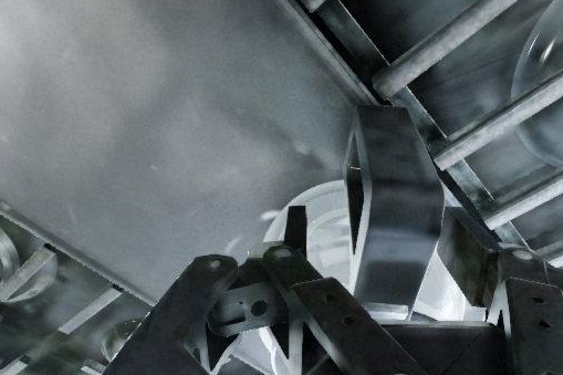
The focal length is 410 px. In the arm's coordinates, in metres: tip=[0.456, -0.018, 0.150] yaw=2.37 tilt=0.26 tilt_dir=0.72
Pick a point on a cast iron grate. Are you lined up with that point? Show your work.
Cast iron grate: pixel (394, 91)
Where the gripper would land: (356, 154)
Error right in the image ≈ 0.018 m
Error up in the image ≈ 0.027 m
Image right, in the arm's axes = (cos(yaw), sin(yaw)) = (cos(2.37), sin(2.37)) = (-0.717, 0.697)
Image up, in the arm's axes = (-sin(yaw), cos(yaw)) = (-0.697, -0.717)
Move = error right × image right + error up × image up = 0.018 × (-0.717, 0.697) + 0.027 × (-0.697, -0.717) = (-0.032, -0.007) m
Target = tip + move = (0.456, -0.018) + (-0.032, -0.007) = (0.424, -0.025) m
Distance to move = √((-0.032)² + (-0.007)²) = 0.033 m
Lined up (within 0.02 m)? 0.033 ≥ 0.02, so no
